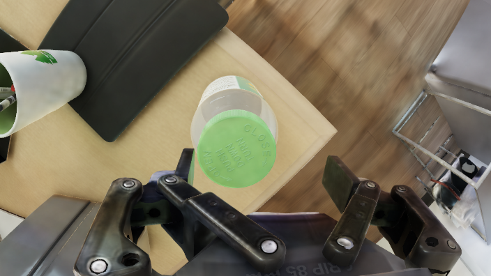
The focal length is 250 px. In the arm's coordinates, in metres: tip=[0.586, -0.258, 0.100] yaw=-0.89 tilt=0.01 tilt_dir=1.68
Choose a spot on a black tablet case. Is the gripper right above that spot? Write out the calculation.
Black tablet case: at (114, 26)
Spot straight below the gripper: (257, 147)
Error right in the image ≈ -0.174 m
Error up in the image ≈ 0.096 m
Image right, in the arm's axes = (cos(yaw), sin(yaw)) = (cos(-0.89), sin(-0.89)) = (0.629, -0.777)
Image up, in the arm's axes = (-sin(yaw), cos(yaw)) = (0.777, 0.629)
Move = error right * image right + error up * image up = -0.174 * (0.629, -0.777) + 0.096 * (0.777, 0.629) = (-0.035, 0.196) m
Goal = tip + move = (0.586, -0.258) + (-0.035, 0.196) = (0.551, -0.062) m
Distance to move = sqrt((-0.035)^2 + 0.196^2) = 0.199 m
Lined up (within 0.02 m)? 0.199 >= 0.02, so no
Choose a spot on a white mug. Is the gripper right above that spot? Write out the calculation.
White mug: at (41, 82)
Spot straight below the gripper: (257, 147)
Error right in the image ≈ -0.212 m
Error up in the image ≈ 0.038 m
Image right, in the arm's axes = (cos(yaw), sin(yaw)) = (cos(-0.89), sin(-0.89)) = (0.629, -0.777)
Image up, in the arm's axes = (-sin(yaw), cos(yaw)) = (0.777, 0.629)
Move = error right * image right + error up * image up = -0.212 * (0.629, -0.777) + 0.038 * (0.777, 0.629) = (-0.104, 0.189) m
Goal = tip + move = (0.586, -0.258) + (-0.104, 0.189) = (0.482, -0.069) m
Distance to move = sqrt((-0.104)^2 + 0.189^2) = 0.216 m
Lined up (within 0.02 m)? 0.216 >= 0.02, so no
